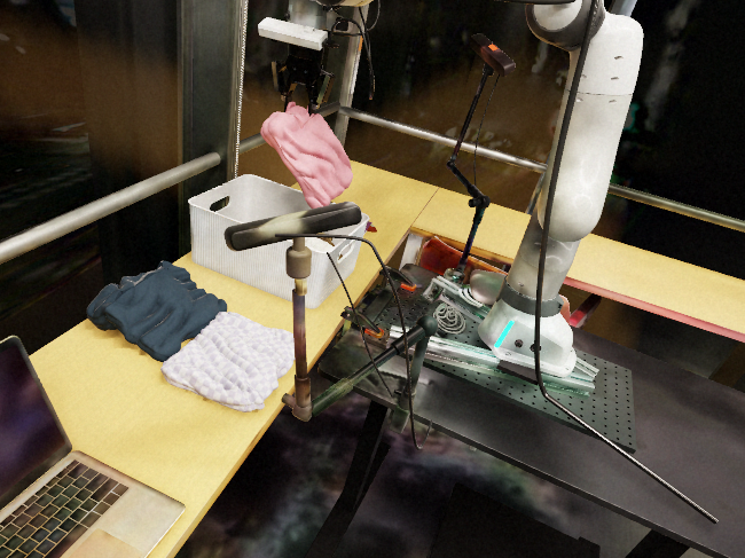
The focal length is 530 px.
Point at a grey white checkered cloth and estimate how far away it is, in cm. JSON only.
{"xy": [230, 370], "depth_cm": 99.4}
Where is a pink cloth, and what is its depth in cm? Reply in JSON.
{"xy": [328, 180], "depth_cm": 122.9}
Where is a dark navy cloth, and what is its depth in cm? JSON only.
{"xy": [157, 330], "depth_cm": 104.5}
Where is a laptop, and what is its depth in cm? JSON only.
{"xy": [67, 540], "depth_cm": 71.0}
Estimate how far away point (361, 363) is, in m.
1.13
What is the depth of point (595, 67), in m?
0.85
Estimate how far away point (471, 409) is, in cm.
107.9
